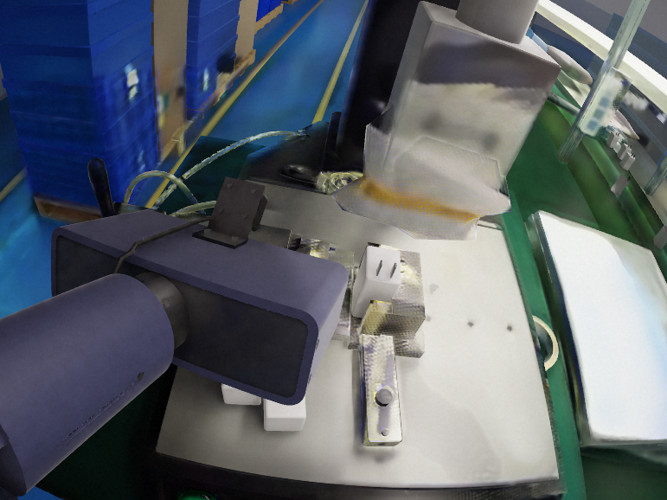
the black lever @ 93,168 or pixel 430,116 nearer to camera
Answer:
pixel 430,116
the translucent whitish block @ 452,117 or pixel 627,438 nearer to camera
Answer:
the translucent whitish block @ 452,117
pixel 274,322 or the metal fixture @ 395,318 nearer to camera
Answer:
pixel 274,322
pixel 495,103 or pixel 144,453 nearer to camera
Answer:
pixel 495,103
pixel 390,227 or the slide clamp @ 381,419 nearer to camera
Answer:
the slide clamp @ 381,419
